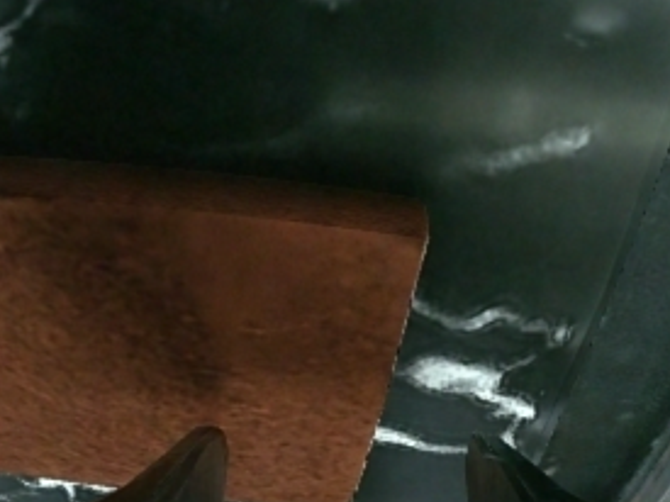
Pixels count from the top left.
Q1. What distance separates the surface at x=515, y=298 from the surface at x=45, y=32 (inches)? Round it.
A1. About 4 in.

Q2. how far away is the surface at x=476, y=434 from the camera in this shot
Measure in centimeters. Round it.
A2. About 14 cm.

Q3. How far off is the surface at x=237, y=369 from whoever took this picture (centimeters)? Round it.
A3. About 15 cm.

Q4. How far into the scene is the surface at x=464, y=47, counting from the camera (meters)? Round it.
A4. About 0.11 m.

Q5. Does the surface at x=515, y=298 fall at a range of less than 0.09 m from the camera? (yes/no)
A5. No.

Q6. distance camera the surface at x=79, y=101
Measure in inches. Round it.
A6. About 5 in.

